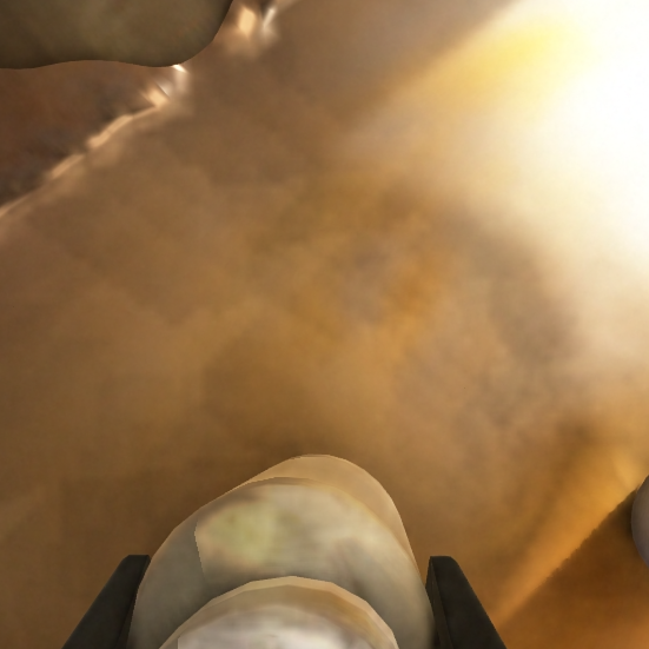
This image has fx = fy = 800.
Input: how far away is pixel <340, 28> from the camera in this shot
(Unit: centimetres)
Output: Estimated at 24.2 centimeters.
Input: So is pixel <200, 412> further from the camera than 40 centimeters, would you say?
Output: No
Input: Estimate the distance between the camera and pixel <345, 121>. (Unit: centimetres)
Output: I'd say 24.1 centimeters.
Input: How far from the camera would you say pixel <14, 548> is, in centimetres?
Output: It's roughly 23.5 centimeters from the lens.
Input: Determine whether pixel <318, 522> is positioned farther from the camera than pixel <205, 621>.
Output: Yes
Input: How far does pixel <205, 621> sit from pixel <200, 412>, in centimetres?
Output: Estimated: 16.7 centimeters.
Input: Give the 3D distance separating pixel <318, 522> and pixel <345, 121>. (Unit: centimetres)
Output: 17.0 centimeters
Input: How far does pixel <167, 604> lie from the point of view of this shot, in centimetres?
Output: I'd estimate 8.8 centimeters.
